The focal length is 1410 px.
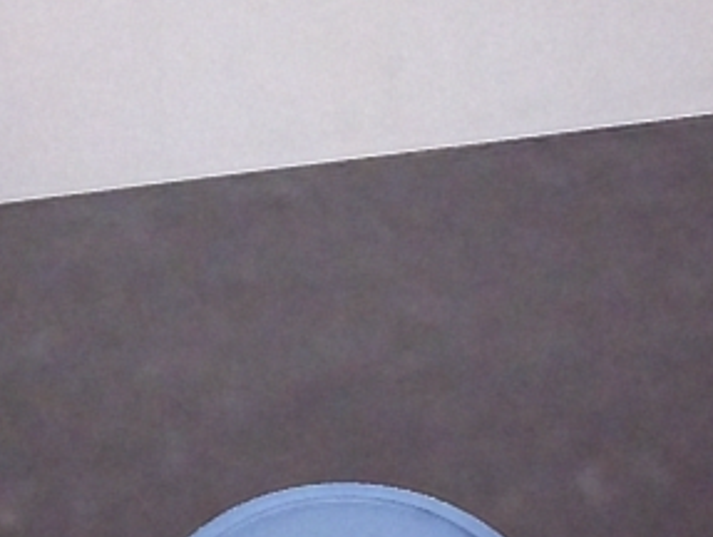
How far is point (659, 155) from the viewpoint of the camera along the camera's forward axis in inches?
21.47

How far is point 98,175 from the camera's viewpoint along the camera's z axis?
527 millimetres

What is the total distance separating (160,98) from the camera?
518mm

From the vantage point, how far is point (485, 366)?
0.430 meters

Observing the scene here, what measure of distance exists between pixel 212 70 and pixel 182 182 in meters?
0.043

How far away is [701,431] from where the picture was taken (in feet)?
1.331

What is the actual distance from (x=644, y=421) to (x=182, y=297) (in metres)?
0.152

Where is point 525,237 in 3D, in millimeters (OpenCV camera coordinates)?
(58, -11, 494)

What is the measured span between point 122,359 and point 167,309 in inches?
1.15

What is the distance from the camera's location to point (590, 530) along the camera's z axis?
37.1 cm

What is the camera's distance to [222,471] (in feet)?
1.274

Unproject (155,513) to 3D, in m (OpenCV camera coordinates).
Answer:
(-0.053, 0.064, 0.374)

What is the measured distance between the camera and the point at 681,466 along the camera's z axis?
1.289 ft

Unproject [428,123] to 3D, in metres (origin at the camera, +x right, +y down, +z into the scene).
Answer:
(0.028, -0.057, 0.555)

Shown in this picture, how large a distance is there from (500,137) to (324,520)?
37.1 cm

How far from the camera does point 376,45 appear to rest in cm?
53.2

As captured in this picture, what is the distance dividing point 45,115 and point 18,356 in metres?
0.114
